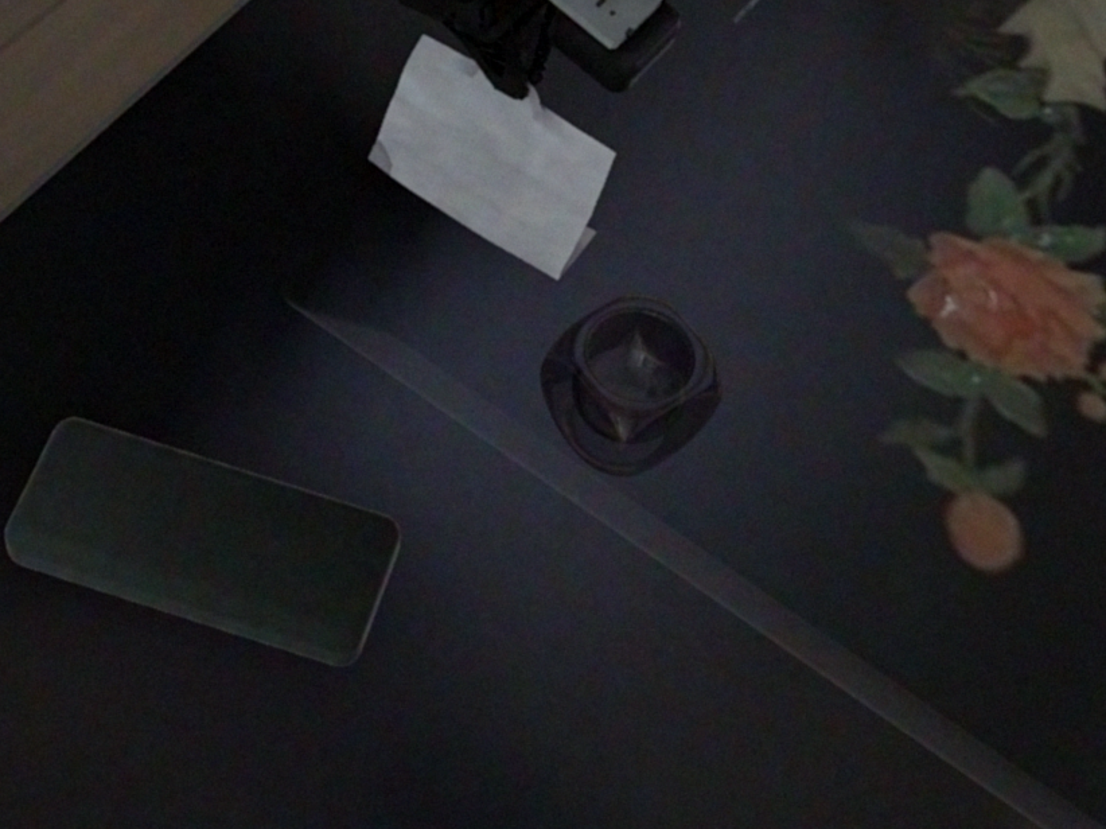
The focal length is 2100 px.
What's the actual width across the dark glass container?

about 77 mm

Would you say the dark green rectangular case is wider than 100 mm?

no

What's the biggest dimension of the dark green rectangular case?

about 155 mm

